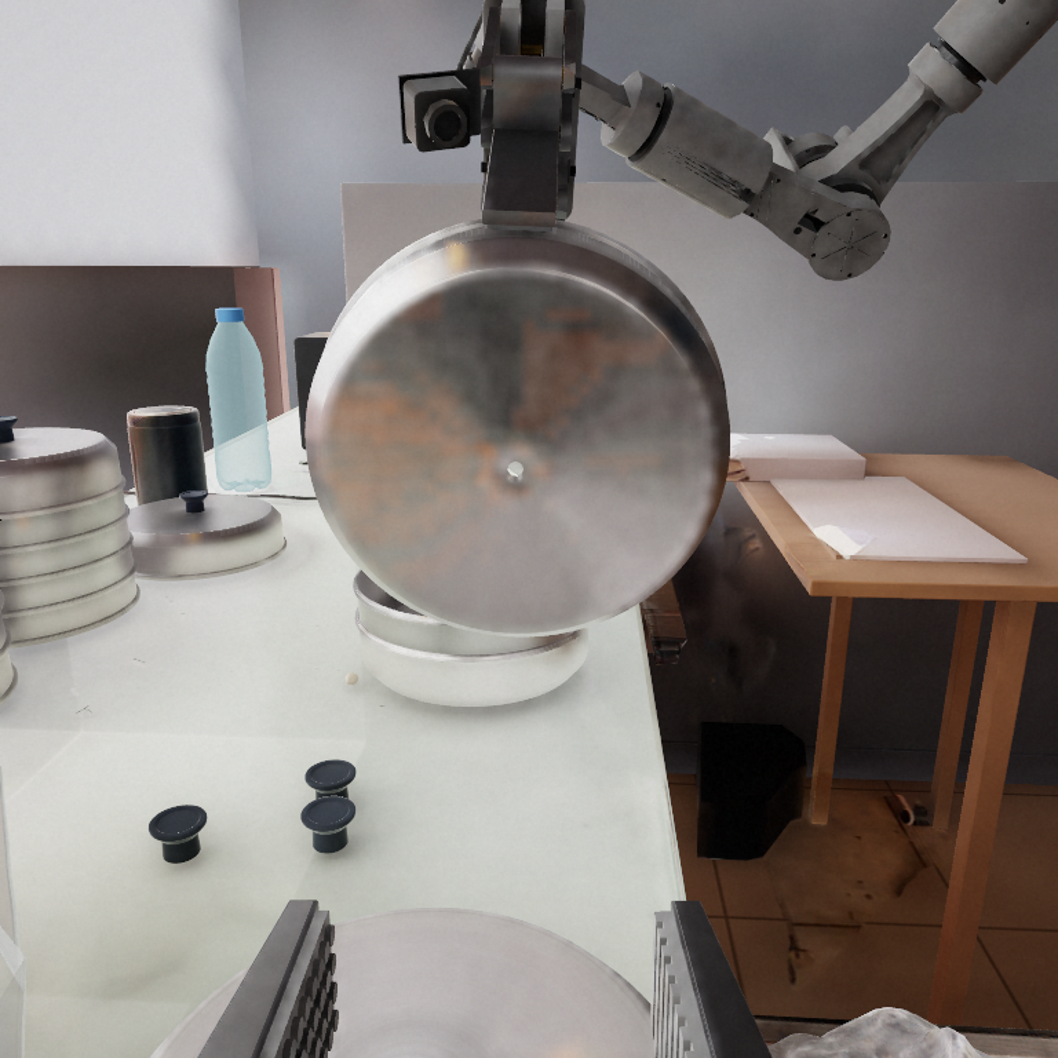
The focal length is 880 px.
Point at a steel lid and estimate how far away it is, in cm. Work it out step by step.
Location: (509, 332)
Edge pixels: (305, 427), (729, 427)
Span in the image = 729 − 305 = 424 px
Actual span ≈ 14.4 cm
Distance = focal length × actual span ÷ span in the image = 880 × 14.4 ÷ 424 = 29.9 cm
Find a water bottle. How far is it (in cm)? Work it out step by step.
Location: (234, 380)
Edge pixels: (229, 322), (246, 491)
Span in the image = √((246 − 229)² + (491 − 322)²) = 170 px
Actual span ≈ 19.1 cm
Distance = focal length × actual span ÷ span in the image = 880 × 19.1 ÷ 170 = 98.9 cm
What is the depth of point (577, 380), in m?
0.288
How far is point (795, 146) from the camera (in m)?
0.714
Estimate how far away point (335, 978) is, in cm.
24.9
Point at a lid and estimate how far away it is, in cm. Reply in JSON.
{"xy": [101, 576], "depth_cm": 64.4}
